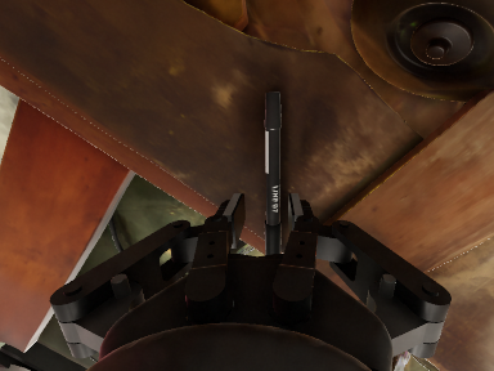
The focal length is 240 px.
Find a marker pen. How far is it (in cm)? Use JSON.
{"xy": [274, 208], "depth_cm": 17.5}
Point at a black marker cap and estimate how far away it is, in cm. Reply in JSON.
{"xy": [272, 232], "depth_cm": 18.1}
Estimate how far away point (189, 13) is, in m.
0.142
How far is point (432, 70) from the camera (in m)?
0.158
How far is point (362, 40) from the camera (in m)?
0.161
